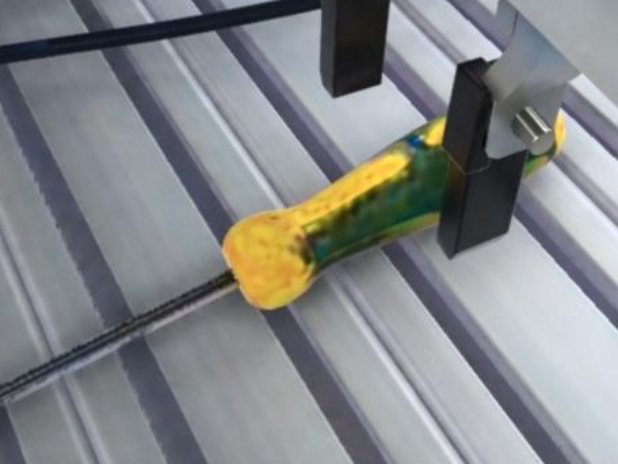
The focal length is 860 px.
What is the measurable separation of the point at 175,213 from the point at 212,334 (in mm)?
45

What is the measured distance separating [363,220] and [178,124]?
0.089 meters

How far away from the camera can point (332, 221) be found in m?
0.235

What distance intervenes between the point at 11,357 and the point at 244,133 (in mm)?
100

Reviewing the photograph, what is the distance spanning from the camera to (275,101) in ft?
1.012

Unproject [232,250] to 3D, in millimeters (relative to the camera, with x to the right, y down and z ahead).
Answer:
(-20, 5, 233)

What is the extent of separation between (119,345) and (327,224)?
64mm

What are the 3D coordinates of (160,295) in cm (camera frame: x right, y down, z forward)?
(-4.3, 1.8, 25.5)

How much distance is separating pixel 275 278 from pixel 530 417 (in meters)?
0.078

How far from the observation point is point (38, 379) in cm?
23.2

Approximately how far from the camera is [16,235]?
0.274 meters

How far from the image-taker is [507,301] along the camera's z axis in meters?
0.241

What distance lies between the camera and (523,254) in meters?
0.249

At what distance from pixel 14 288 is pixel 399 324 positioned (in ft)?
0.377

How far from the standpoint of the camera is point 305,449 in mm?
224

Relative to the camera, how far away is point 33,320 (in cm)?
25.7

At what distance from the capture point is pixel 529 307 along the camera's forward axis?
23.9 centimetres

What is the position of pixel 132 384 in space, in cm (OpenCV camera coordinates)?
(-5.0, 4.3, 25.0)
